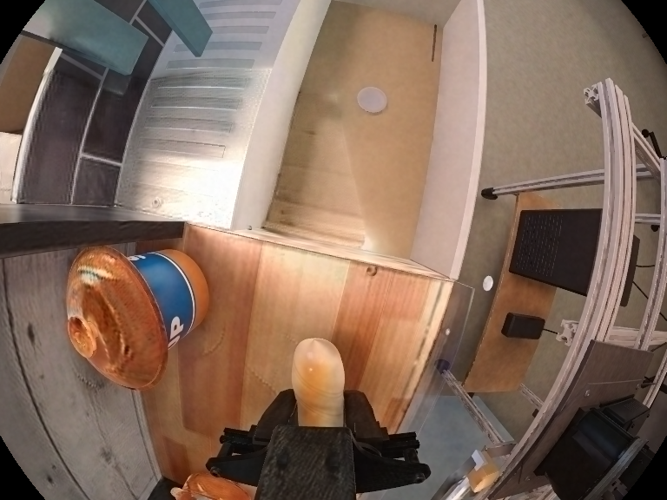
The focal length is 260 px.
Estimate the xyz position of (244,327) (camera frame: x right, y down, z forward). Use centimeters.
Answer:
(-6.5, 5.6, 17.8)

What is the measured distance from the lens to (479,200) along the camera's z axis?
2.324 feet

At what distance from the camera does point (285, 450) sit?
68mm

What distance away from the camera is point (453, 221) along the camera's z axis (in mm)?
190

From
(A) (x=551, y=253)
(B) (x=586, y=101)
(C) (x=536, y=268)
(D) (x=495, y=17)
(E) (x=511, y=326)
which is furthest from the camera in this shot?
(D) (x=495, y=17)

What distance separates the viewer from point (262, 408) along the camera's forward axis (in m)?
0.19

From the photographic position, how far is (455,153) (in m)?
0.20

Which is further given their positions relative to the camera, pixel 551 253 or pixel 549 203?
pixel 549 203

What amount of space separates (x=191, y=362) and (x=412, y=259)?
23.4 centimetres

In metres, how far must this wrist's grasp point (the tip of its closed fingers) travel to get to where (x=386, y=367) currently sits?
0.06

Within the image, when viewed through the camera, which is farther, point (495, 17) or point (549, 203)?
point (495, 17)

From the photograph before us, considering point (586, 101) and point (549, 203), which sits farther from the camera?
point (549, 203)

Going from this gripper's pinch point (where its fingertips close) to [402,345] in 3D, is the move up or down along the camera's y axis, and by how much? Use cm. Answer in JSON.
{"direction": "up", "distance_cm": 2.4}

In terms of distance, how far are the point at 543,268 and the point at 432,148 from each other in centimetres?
39.9

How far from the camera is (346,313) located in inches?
7.02

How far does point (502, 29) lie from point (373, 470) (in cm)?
131.0

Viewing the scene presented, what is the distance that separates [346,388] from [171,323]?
135 millimetres

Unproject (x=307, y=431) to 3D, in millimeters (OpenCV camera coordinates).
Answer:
(-10, 66, 79)

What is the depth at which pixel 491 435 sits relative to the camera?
1.266 ft

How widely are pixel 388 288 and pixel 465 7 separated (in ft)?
1.07

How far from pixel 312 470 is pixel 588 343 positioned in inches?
9.00

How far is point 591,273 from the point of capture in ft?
0.98

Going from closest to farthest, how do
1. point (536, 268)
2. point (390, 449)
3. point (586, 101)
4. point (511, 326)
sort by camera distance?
point (390, 449) → point (586, 101) → point (536, 268) → point (511, 326)

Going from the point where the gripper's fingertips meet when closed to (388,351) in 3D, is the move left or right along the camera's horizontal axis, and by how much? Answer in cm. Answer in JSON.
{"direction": "right", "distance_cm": 4.9}

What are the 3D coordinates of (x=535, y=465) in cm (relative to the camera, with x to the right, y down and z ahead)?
(19.3, 20.7, 13.6)

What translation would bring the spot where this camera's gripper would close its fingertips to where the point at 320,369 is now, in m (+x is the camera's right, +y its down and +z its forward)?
(0.002, -0.037, -0.027)

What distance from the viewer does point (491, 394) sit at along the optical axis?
0.79 meters
